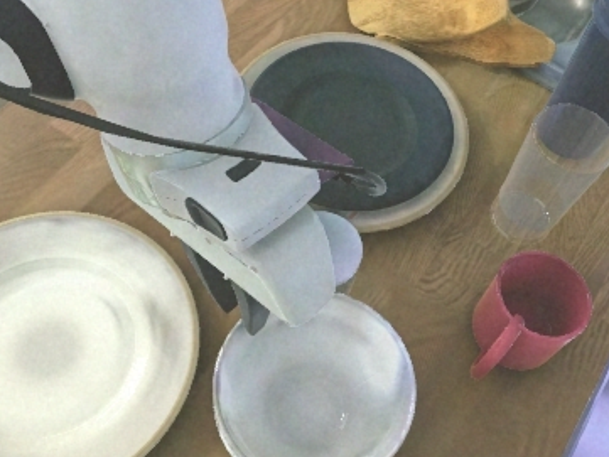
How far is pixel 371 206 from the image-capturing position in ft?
2.310

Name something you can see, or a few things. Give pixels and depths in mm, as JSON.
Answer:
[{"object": "tall clear glass", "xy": [530, 198], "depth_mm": 657}, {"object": "red mug", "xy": [554, 307], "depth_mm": 671}, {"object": "white bowl", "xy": [284, 415], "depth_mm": 614}, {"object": "white plate", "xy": [17, 373], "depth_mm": 627}]

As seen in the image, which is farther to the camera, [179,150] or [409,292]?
[409,292]

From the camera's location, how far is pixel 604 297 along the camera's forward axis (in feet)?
2.321

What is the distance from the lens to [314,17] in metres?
0.860

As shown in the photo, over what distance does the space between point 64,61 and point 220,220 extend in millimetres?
115

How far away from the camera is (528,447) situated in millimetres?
633

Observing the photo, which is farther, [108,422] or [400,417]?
[108,422]

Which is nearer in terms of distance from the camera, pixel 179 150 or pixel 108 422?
pixel 179 150

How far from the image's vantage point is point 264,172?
0.404m

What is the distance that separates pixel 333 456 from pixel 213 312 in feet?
0.566

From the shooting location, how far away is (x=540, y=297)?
681 mm

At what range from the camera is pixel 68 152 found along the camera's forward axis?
2.441 feet

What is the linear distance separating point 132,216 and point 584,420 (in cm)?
46.7

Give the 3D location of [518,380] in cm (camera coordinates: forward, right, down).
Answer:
(66.1, 19.4, 13.7)

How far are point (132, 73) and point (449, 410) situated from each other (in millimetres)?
429

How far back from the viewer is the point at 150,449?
589 mm

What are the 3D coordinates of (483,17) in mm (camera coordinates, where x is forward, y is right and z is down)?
(796, 199, -235)
